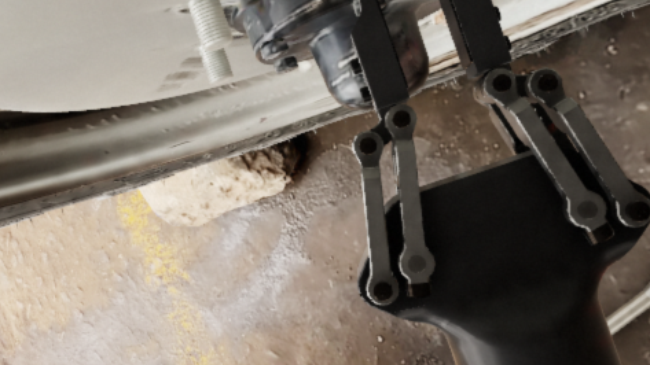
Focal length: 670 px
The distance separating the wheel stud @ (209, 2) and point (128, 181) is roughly 36 cm.
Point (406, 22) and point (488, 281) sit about 12 cm from each other.
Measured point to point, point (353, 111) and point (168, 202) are 26 cm apart.
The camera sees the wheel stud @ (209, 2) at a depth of 25 cm.
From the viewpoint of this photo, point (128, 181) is 58 cm away.
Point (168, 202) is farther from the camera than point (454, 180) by 56 cm.
